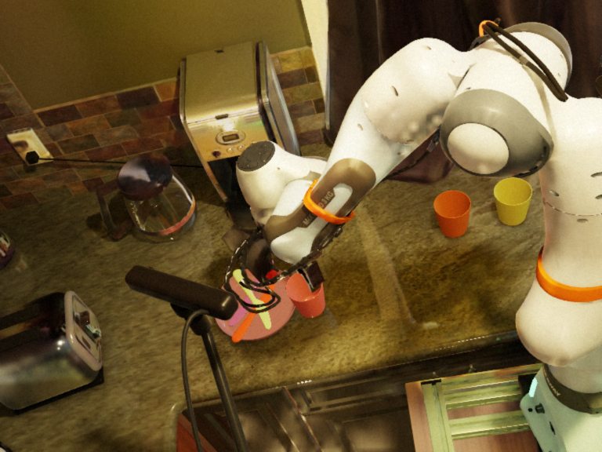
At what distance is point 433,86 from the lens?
0.770 m

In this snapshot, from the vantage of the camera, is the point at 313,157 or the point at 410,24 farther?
the point at 410,24

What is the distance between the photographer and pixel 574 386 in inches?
40.24

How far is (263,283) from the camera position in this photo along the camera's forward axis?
101.0 cm

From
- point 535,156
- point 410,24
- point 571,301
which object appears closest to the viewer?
point 535,156

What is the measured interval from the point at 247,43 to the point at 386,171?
67.4cm

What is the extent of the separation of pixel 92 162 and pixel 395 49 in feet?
2.683

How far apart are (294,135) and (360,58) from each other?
265mm

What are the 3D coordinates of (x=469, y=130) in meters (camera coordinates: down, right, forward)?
(-0.101, 0.179, 0.701)

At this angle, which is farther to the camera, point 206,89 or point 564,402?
point 206,89

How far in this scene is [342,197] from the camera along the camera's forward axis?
0.907m

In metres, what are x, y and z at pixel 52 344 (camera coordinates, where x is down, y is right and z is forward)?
(0.230, -0.483, 1.290)

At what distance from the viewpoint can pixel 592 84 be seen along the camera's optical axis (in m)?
1.504

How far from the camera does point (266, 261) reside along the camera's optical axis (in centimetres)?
114.1

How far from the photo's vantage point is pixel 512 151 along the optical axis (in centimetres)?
69.6

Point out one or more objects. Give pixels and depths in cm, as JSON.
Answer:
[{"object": "carafe lid", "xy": [149, 169], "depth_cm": 152.6}, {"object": "yellow plastic cup", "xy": [520, 191], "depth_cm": 141.9}, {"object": "orange plastic cup", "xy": [447, 206], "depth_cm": 145.0}, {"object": "steel toaster", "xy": [45, 373], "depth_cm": 131.9}, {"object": "glass carafe", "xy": [156, 214], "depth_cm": 154.3}]

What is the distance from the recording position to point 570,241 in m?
0.802

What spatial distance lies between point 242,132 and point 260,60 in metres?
0.166
